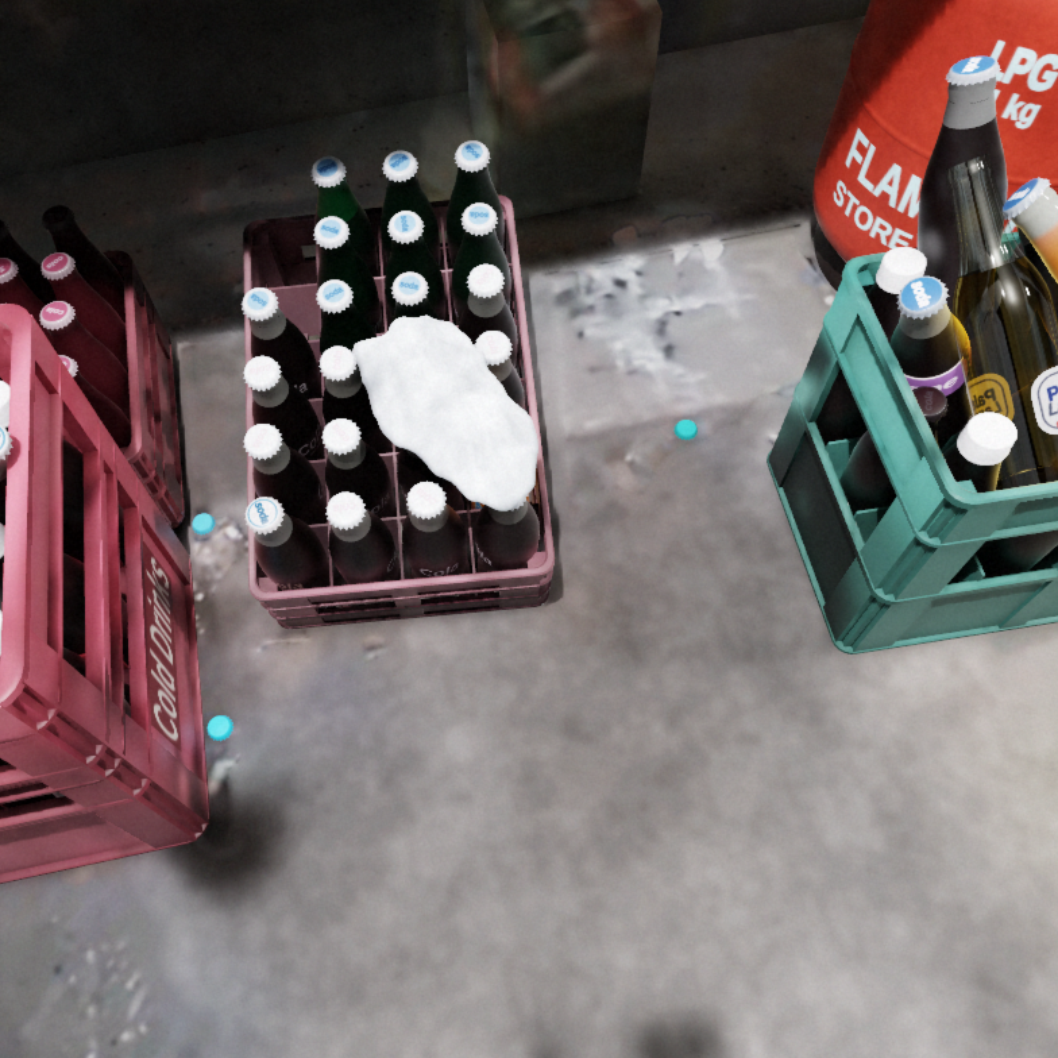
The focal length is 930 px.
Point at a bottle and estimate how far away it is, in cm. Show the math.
Pixel: (431, 516)
Edges: (402, 532), (464, 526)
Size in the image = √((464 − 402)² + (532 − 526)²) = 62 px
True size ≈ 5.1 cm
Distance from the camera = focal length × true size / size in the image = 930 × 5.1 / 62 = 76.5 cm
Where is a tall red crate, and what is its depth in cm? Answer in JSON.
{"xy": [128, 798], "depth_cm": 66.7}
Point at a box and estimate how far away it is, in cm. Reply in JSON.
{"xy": [593, 31], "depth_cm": 92.8}
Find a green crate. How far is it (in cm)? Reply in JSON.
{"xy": [931, 535], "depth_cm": 65.5}
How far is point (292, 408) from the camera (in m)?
0.780
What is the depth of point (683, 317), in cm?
103.0
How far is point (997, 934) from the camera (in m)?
0.721
